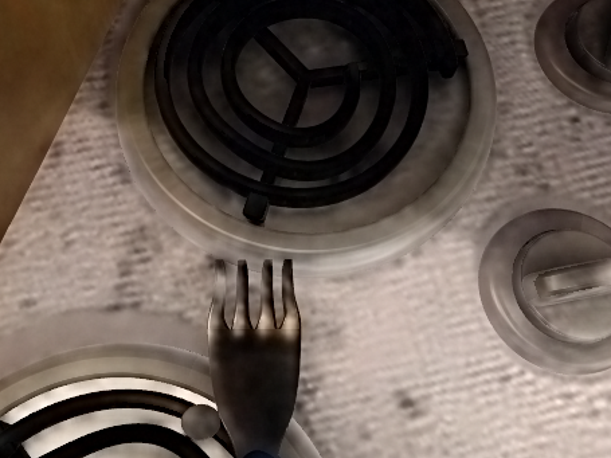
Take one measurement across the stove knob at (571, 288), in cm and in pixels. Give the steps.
Physical size ≈ 3.6 cm
Edges: (559, 340), (586, 232)
Apparent size = √((586 − 559)² + (340 − 232)²) = 111 px
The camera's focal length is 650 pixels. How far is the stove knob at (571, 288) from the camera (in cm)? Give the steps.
Depth = focal length × physical size / apparent size = 650 × 3.6 / 111 = 21.1 cm
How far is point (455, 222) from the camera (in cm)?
21.7
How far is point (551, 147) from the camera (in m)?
0.23
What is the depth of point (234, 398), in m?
0.17
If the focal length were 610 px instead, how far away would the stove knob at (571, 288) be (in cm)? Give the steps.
Depth = focal length × physical size / apparent size = 610 × 3.6 / 111 = 19.8 cm
